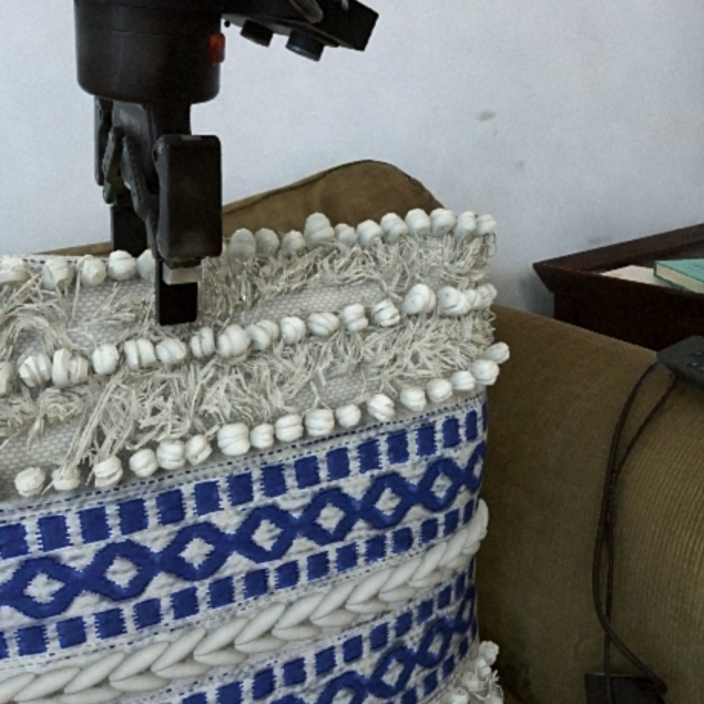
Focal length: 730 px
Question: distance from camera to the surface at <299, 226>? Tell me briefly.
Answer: Somewhere near 0.743 meters.

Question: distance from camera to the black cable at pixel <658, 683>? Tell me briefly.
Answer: Somewhere near 0.510 meters.

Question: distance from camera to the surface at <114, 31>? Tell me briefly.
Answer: Somewhere near 0.324 meters.

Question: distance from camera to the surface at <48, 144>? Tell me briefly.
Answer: Somewhere near 0.800 meters.

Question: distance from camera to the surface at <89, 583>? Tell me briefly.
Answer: Somewhere near 0.404 meters.

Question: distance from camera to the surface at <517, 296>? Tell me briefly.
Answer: Somewhere near 1.249 meters.

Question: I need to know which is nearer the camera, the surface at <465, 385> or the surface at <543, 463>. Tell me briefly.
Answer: That's the surface at <465, 385>.

